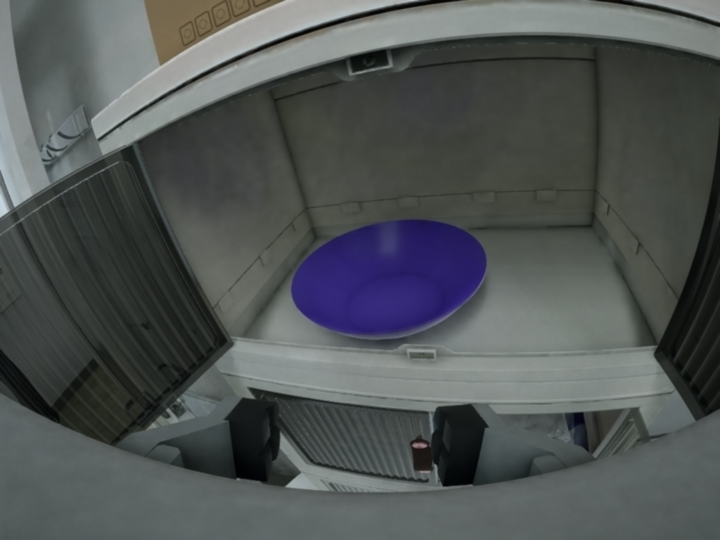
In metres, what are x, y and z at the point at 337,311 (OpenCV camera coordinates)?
(-0.024, 0.045, 0.349)

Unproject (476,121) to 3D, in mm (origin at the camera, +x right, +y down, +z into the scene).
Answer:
(149, -190, 371)

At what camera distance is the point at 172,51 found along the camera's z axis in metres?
0.156

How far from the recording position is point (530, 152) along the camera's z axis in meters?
0.371

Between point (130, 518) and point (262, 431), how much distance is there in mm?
46

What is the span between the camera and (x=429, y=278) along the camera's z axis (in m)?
0.376

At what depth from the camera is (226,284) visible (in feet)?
1.136

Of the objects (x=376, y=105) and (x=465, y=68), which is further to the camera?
(x=376, y=105)

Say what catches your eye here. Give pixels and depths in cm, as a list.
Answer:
- plate [382,296]: 36.8 cm

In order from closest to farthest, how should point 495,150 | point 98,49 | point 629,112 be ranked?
point 629,112 < point 495,150 < point 98,49

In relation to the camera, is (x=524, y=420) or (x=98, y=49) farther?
(x=98, y=49)

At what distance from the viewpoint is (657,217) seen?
0.694 feet

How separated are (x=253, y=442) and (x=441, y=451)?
0.157 ft

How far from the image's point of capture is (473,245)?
33.2 centimetres

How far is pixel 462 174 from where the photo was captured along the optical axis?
419mm

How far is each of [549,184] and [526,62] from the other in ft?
0.549

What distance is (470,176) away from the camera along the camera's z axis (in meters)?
0.416

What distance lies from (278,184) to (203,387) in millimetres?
1062
